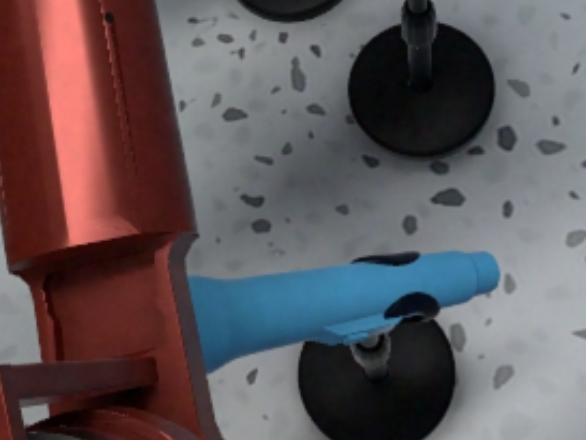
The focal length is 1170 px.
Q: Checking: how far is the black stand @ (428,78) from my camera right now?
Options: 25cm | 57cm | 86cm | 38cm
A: 86cm
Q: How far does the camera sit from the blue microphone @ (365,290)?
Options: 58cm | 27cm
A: 58cm
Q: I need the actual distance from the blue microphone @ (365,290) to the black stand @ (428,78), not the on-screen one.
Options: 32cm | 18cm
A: 32cm
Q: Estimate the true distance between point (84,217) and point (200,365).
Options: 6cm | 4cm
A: 6cm
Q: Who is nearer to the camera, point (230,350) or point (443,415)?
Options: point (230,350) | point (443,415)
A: point (230,350)
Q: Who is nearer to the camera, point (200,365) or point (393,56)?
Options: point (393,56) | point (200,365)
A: point (200,365)
